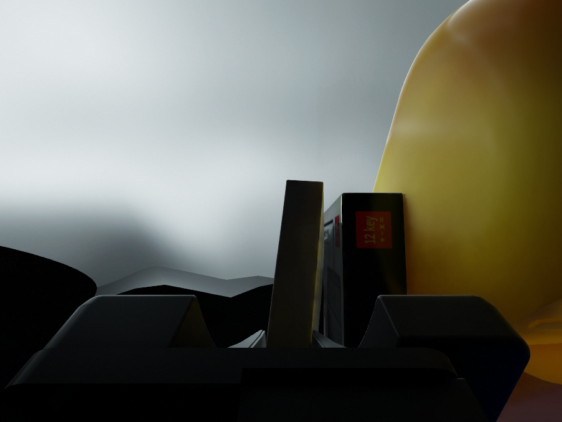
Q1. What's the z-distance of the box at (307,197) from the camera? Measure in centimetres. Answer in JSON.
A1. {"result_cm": 14.4}

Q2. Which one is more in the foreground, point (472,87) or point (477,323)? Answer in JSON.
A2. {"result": "point (477,323)"}

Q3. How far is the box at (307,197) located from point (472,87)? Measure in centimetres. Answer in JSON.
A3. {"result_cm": 7.9}

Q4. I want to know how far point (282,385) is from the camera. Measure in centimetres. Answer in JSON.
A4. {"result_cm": 3.8}

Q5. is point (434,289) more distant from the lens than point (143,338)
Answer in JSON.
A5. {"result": true}

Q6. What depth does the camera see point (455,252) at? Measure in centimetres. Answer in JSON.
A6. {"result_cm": 11.7}

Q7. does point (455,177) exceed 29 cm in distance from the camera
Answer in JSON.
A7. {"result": false}

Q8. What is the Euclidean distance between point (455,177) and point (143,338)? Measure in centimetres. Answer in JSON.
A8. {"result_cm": 12.1}

